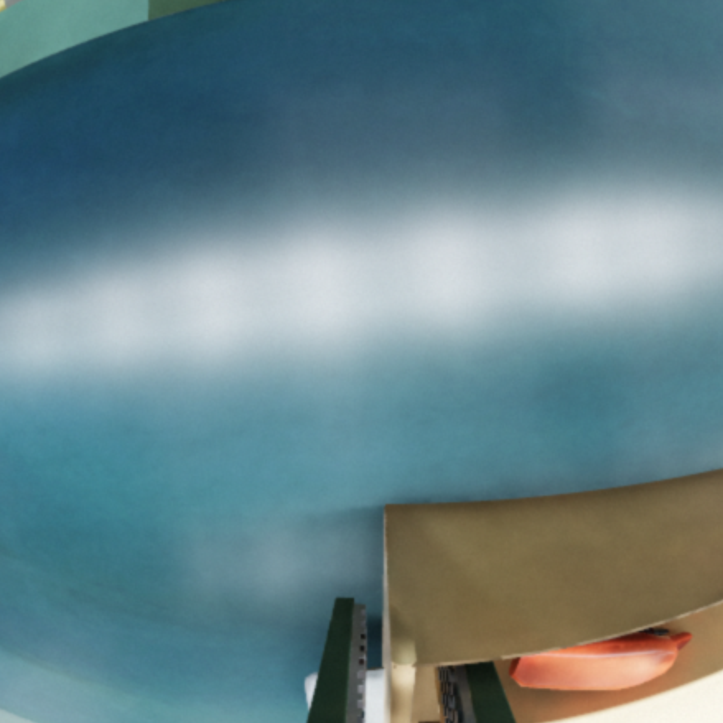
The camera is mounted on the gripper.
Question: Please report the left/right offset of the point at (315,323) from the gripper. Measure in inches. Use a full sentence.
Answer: Taken left-right from the claw, the point at (315,323) is located 0.9 in to the left.

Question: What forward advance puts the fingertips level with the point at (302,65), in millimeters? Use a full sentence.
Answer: The remaining forward travel before the fingers are even with the point at (302,65) is 40 mm.

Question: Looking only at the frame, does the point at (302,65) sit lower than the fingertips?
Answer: No.

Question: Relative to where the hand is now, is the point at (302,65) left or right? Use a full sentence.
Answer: Compared with the jaws, the point at (302,65) is off to the left.

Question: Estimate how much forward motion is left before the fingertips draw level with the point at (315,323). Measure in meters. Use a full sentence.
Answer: The forward offset of the point at (315,323) from the gripper's fingertips along the gripper's pointing direction is 0.040 m.

